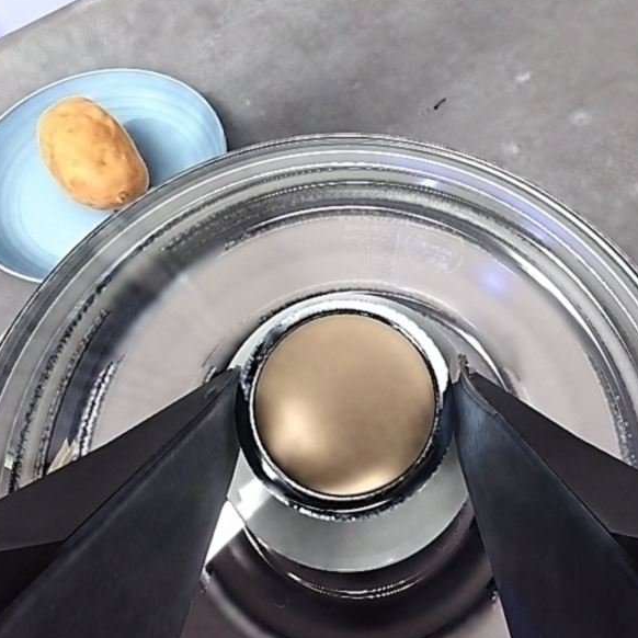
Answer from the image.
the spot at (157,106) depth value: 15.1 inches.
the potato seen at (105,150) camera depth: 12.3 inches.
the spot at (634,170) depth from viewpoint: 13.0 inches.
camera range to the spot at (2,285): 13.6 inches.
